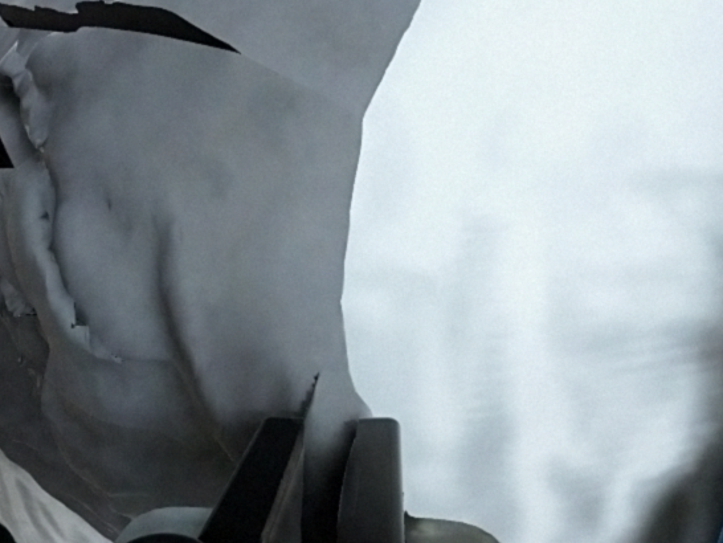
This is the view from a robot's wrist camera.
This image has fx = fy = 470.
> What's the distance from my viewpoint to the surface at <280, 164>?
A: 0.055 m
B: 0.088 m
C: 0.140 m
D: 0.034 m
B
> Tell me which of the surface at <360, 223> and the surface at <31, 470> is more distant from the lens.
A: the surface at <31, 470>
B: the surface at <360, 223>
A
> The surface at <609, 90> — depth?
A: 0.525 m
B: 0.132 m
C: 1.044 m
D: 0.264 m
B
> Next, the distance between the surface at <31, 470> and the surface at <378, 229>.
A: 0.225 m
B: 0.049 m
C: 0.105 m
A
